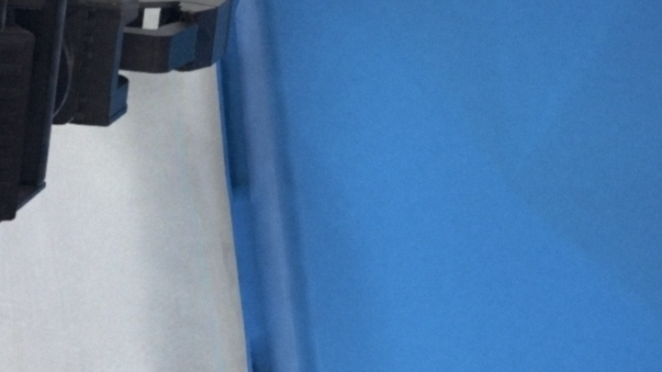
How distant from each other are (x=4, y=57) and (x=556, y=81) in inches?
13.54

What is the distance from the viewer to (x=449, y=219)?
1.160 metres

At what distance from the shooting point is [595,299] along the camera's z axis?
1.145 meters

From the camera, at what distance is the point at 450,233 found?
115.8 centimetres

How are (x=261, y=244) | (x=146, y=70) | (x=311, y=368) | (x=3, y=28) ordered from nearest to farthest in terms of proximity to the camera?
1. (x=3, y=28)
2. (x=146, y=70)
3. (x=311, y=368)
4. (x=261, y=244)

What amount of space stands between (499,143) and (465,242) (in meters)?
0.049

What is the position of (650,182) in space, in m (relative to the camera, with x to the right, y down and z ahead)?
(0.140, -0.002, 1.163)

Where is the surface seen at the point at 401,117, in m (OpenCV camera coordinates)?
(0.031, -0.031, 1.178)

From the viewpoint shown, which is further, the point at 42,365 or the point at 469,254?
the point at 42,365

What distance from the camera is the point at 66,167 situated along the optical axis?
1.263 meters

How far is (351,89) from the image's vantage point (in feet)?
3.883

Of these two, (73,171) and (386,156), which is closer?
(386,156)

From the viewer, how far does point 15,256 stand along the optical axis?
1.249 metres

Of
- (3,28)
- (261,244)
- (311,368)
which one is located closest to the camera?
(3,28)

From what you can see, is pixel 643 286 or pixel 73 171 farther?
pixel 73 171

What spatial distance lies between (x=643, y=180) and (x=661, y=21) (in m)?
0.077

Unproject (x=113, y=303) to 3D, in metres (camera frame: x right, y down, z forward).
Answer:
(-0.102, 0.055, 1.238)

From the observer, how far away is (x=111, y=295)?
1.240 m

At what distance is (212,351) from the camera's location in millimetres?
1228

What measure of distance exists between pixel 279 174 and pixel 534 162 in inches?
4.47

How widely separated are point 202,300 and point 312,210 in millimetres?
99

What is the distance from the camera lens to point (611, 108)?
117.6cm

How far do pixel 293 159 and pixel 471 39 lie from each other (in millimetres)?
98
